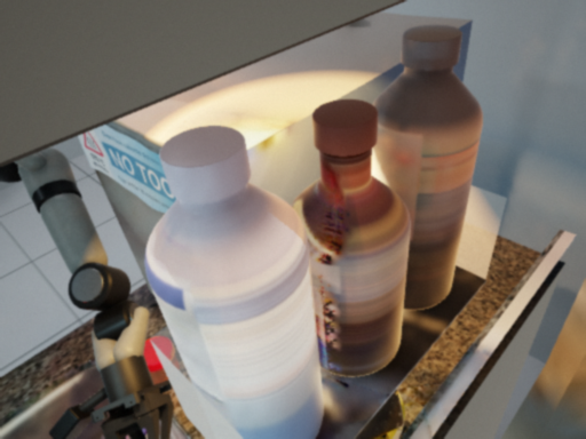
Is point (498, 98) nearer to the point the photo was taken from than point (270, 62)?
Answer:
No
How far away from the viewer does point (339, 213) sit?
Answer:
27.0 centimeters
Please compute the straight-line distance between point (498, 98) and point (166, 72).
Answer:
142.9 centimeters
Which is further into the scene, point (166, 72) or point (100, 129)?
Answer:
Point (100, 129)
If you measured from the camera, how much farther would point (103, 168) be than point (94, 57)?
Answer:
53.8 centimeters
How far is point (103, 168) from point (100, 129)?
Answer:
8.9 centimeters
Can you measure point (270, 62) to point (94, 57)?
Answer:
57.0 centimeters
